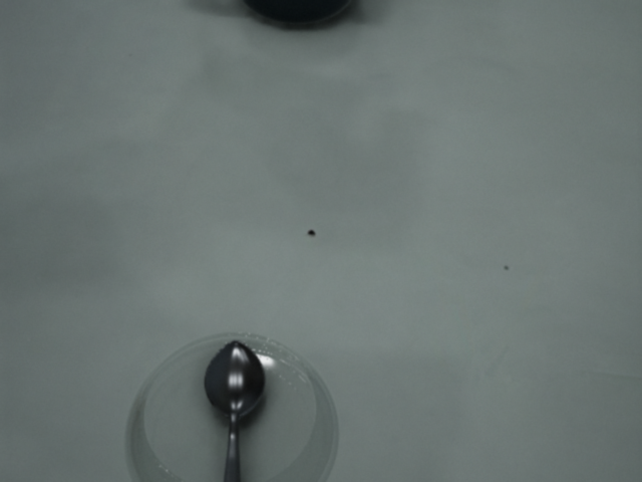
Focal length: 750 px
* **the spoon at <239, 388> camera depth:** 345 millimetres
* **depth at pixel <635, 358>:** 369 millimetres
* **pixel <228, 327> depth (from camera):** 372 millimetres
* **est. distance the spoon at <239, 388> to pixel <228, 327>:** 37 millimetres
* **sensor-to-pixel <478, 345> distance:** 371 millimetres
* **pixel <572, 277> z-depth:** 401 millimetres
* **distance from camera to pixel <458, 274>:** 400 millimetres
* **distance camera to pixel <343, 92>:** 496 millimetres
